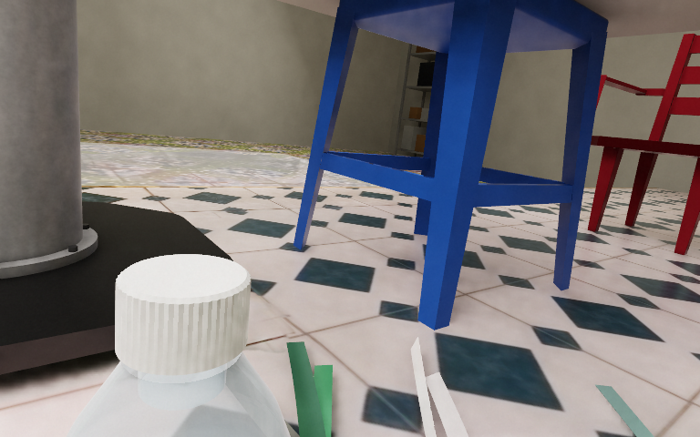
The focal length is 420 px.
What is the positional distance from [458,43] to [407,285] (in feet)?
1.235

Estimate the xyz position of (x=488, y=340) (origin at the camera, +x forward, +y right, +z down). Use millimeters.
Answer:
(540, 181, 158)

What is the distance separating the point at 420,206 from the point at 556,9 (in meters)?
0.524

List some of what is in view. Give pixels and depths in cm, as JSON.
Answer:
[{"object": "cut green strip", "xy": [313, 428], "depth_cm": 31.6}, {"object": "red chair", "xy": [692, 43], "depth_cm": 144.1}]

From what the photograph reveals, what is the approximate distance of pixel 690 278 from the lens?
3.118ft

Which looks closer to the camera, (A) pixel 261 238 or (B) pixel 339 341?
(B) pixel 339 341

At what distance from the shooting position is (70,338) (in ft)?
1.177

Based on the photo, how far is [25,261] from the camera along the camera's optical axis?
460 millimetres

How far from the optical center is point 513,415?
1.302ft

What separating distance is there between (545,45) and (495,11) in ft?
0.908

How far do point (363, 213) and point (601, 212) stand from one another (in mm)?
781

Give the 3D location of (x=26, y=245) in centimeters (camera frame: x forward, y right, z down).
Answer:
(46.4, -36.0, 3.0)

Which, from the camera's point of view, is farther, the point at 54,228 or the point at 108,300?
the point at 54,228

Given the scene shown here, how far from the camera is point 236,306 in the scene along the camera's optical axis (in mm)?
99

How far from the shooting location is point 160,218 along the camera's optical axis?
0.729m

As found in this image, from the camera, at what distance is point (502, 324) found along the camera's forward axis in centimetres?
59.1

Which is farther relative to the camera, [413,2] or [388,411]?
[413,2]

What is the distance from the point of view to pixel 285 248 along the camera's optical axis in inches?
31.97
